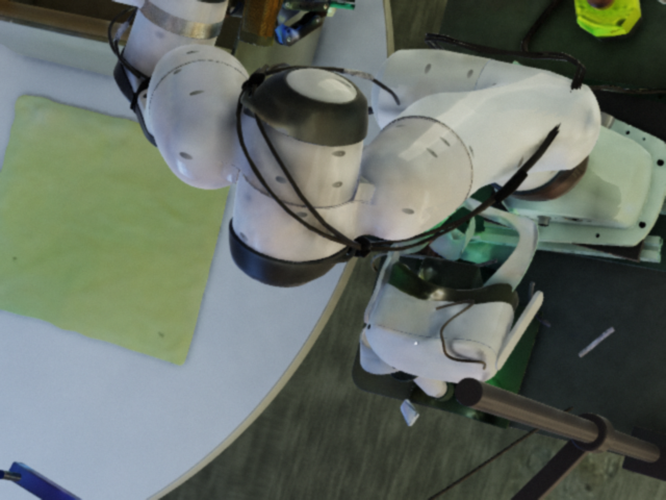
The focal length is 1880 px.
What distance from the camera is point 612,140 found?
7.463 feet

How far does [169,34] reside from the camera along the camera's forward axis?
2.09m

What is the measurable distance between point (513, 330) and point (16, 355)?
2.725 ft

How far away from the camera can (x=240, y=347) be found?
2614mm

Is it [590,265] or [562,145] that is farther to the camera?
[590,265]

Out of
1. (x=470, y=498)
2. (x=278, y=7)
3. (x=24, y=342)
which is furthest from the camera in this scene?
(x=470, y=498)

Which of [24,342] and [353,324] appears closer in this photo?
[24,342]

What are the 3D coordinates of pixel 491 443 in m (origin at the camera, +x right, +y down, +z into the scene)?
(0.271, 0.330, 3.216)

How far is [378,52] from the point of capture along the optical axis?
2617 millimetres

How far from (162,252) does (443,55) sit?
2.447 feet

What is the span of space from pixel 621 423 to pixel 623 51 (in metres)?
0.48

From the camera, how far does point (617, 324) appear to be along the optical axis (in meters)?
2.37

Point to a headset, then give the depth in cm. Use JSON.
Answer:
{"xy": [460, 322], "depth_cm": 221.0}

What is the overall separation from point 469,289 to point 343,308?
109.0 cm

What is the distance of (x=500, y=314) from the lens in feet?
7.30

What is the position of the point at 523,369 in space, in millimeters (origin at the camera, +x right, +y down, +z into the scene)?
(243, 151, 2394)

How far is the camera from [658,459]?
2315 millimetres

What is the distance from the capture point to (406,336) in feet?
7.25
